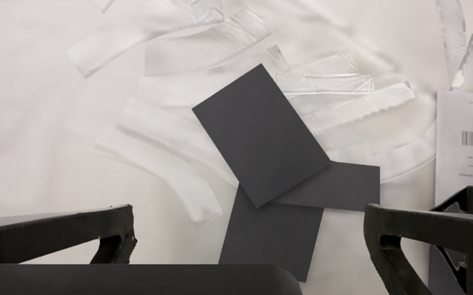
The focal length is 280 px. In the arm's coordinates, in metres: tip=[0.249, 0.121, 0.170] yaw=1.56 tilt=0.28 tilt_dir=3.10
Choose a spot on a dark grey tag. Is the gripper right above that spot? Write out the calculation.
Dark grey tag: pixel (272, 156)
Spot straight below the gripper: (241, 191)
Error right in the picture ≈ 0.026 m
Error up in the picture ≈ 0.028 m
Picture right, in the arm's axes = (cos(yaw), sin(yaw)) = (cos(1.56), sin(1.56)) = (0.011, 1.000)
Picture up, in the arm's axes = (-sin(yaw), cos(yaw)) = (-1.000, 0.011)
Move = error right * picture right + error up * picture up = 0.026 * (0.011, 1.000) + 0.028 * (-1.000, 0.011) = (-0.028, 0.026) m
Target = tip + move = (0.249, 0.121) + (-0.028, 0.026) = (0.221, 0.147) m
Length of the move = sqrt((-0.028)^2 + 0.026^2) = 0.038 m
Lined up (within 0.02 m)? 0.038 >= 0.02, so no
